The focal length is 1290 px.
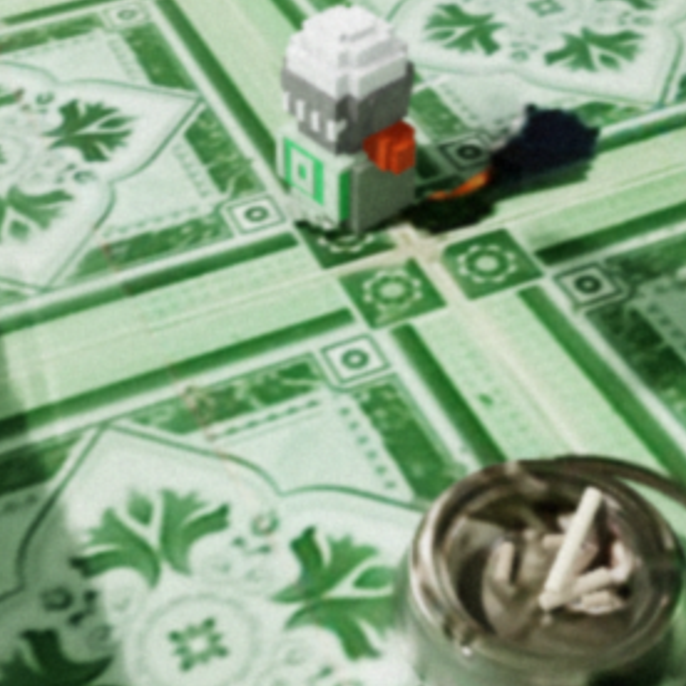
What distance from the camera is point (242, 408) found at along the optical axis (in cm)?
49.6

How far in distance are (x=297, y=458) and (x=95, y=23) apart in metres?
0.339

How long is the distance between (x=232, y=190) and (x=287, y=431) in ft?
0.503

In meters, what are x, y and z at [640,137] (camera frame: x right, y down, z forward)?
(0.140, -0.097, 0.613)

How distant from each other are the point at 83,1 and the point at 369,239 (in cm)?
26.8

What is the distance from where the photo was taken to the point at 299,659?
415mm

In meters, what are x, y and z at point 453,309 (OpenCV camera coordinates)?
(0.045, -0.014, 0.532)

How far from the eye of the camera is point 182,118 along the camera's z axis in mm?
639

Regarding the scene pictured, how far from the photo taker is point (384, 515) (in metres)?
0.456

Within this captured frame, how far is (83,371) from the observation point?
513 millimetres

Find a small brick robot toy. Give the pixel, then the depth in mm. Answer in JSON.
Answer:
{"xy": [364, 142], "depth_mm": 546}

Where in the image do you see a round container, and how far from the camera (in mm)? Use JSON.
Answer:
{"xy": [495, 664], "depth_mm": 380}

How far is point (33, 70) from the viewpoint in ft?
2.215

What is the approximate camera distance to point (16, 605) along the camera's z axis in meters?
0.434

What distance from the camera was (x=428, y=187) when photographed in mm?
591
